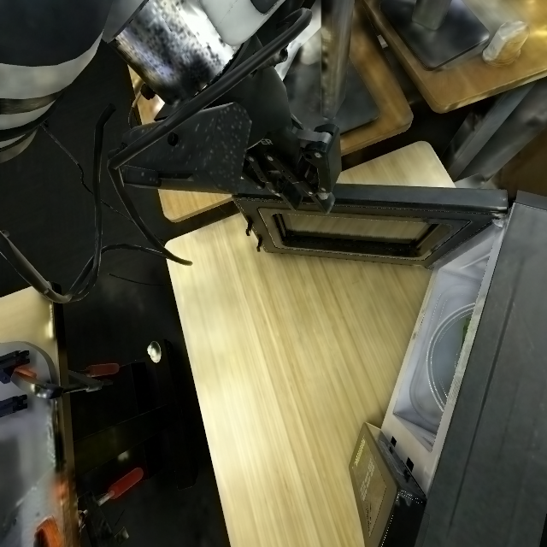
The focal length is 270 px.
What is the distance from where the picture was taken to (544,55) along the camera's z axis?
1.774 ft

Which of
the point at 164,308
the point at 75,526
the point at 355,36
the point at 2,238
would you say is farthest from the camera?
the point at 164,308

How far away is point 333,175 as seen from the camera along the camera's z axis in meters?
0.248

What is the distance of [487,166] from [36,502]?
1.830 meters

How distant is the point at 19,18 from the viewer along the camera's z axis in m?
0.082

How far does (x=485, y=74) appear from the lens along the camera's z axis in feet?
1.813

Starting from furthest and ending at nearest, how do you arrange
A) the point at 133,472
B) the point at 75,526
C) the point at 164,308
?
the point at 164,308
the point at 133,472
the point at 75,526

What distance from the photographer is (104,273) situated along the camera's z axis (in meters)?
1.470

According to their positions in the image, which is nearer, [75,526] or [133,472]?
[75,526]

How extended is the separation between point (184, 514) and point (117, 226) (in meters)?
1.433

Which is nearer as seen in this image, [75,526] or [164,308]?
[75,526]

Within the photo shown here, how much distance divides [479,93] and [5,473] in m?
1.081

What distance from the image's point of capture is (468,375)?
0.935 feet

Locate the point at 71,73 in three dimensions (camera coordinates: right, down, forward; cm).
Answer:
(-8.3, -8.2, 11.1)

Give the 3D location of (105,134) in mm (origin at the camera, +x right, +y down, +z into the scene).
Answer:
(-1076, -890, 1723)

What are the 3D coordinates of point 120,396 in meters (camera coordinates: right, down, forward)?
(-0.611, 0.491, 1.077)

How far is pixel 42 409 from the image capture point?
1.430ft

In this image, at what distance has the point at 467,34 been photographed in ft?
1.875

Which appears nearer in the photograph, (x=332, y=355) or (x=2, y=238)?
(x=2, y=238)

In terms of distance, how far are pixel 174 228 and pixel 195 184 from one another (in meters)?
1.420

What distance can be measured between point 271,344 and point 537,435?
1.353 ft

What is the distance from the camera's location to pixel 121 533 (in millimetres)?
465

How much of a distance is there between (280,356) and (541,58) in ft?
2.633
